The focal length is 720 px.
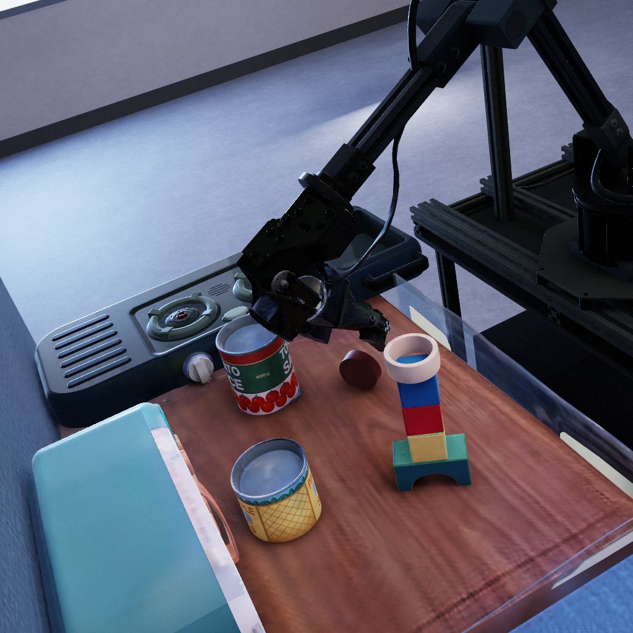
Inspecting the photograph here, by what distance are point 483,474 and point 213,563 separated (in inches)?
11.29

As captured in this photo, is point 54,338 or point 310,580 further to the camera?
point 54,338

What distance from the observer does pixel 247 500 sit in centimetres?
56.8

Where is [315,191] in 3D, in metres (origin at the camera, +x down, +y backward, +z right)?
(-0.094, -0.544, -0.001)

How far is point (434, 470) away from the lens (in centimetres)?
59.0

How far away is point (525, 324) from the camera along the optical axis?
3.698 feet

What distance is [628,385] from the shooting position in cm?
109.6

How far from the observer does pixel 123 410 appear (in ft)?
2.58

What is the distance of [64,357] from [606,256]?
0.61m

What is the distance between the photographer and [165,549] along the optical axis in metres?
0.41

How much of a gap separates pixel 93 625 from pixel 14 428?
0.770ft

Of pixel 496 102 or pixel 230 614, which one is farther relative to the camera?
pixel 496 102

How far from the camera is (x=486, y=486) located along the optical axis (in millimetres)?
593

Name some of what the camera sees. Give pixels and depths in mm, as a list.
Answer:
- ring [428,346]: 554 mm
- cube [426,444]: 576 mm
- teal toy microwave [96,522]: 439 mm
- round block [361,374]: 717 mm
- tomato sauce can [245,364]: 697 mm
- arch block [462,475]: 590 mm

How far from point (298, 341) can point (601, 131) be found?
0.38 m

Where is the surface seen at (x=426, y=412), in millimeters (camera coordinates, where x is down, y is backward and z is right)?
(74, -559, 85)

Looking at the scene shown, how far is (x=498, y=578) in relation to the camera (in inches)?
20.44

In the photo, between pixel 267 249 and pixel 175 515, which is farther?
pixel 267 249
